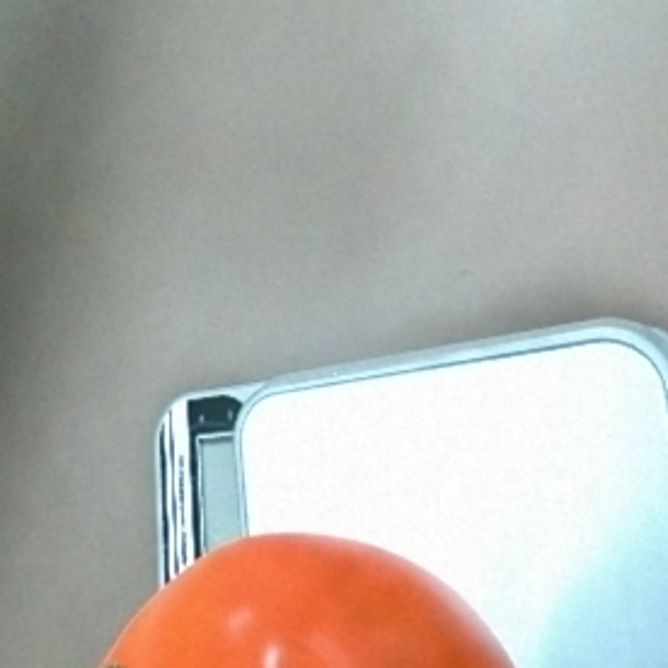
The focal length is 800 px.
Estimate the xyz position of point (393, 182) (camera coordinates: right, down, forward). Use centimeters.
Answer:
(2.2, -5.8, 29.9)

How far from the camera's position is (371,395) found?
251mm

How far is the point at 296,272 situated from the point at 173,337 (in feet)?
0.22

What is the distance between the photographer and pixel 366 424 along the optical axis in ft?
0.82

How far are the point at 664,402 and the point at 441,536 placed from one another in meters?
0.07

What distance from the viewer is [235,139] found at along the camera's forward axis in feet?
1.11

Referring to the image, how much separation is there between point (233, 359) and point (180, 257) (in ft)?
0.18

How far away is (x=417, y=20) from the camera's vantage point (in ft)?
0.98

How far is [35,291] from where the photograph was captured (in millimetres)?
391

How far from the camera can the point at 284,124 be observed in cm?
32.6

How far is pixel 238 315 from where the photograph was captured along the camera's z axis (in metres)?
0.33

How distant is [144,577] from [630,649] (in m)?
0.20

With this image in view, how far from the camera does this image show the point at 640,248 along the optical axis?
0.830 feet

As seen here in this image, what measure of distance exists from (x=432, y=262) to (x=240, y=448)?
0.311ft

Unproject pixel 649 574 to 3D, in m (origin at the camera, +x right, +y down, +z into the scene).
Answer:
(0.081, 0.061, 0.208)

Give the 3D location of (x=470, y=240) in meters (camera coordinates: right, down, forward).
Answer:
(0.049, -0.034, 0.281)

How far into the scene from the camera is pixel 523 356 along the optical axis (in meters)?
0.23
